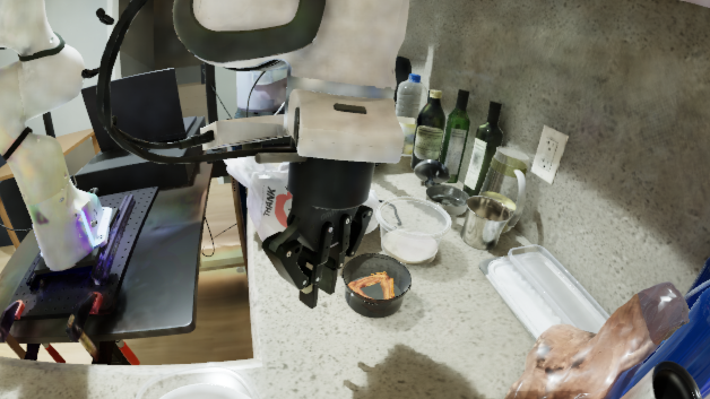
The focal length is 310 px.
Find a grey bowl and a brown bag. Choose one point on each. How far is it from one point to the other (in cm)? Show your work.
Grey bowl: at (368, 261), depth ~ 50.1 cm
Brown bag: at (542, 396), depth ~ 28.3 cm
Difference across the image ~ 25.5 cm
Depth difference = 50.1 - 28.3 = 21.8 cm
Distance = sqrt(difference across the image**2 + depth difference**2) = sqrt(25.5**2 + 21.8**2) = 33.5 cm
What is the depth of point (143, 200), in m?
0.662
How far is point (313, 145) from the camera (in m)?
0.167
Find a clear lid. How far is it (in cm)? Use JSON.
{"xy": [561, 292], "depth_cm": 48.3}
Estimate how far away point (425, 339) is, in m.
0.410
